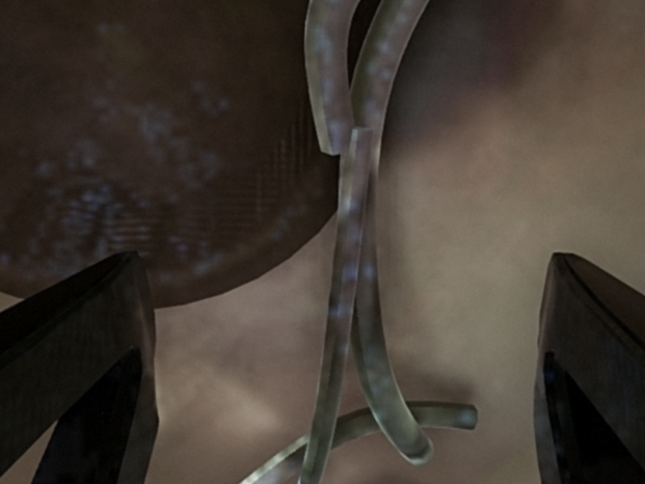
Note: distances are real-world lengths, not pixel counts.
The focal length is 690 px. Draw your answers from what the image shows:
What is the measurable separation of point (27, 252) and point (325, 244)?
5.6 cm

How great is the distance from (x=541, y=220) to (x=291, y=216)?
4.5 cm

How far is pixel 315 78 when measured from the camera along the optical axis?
9.1 centimetres

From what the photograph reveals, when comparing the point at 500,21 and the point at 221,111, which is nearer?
the point at 500,21

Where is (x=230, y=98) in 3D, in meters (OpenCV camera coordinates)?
(-0.017, -0.027, 0.129)

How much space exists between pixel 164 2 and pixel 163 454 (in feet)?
0.321

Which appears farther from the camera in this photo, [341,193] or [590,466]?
[341,193]

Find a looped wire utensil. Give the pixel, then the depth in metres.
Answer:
(328,17), 0.086 metres

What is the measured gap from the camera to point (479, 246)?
125 millimetres

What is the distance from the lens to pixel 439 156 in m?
0.116

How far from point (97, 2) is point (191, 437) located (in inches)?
3.66

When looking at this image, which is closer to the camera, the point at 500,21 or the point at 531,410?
the point at 500,21

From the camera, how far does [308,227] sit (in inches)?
4.92

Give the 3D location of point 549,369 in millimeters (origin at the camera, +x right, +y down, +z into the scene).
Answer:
(26, 15, 80)

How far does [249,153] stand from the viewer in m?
0.136

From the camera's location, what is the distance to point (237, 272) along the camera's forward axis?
0.432 ft

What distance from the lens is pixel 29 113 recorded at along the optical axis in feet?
0.437

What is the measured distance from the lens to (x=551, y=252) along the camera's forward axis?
0.125m
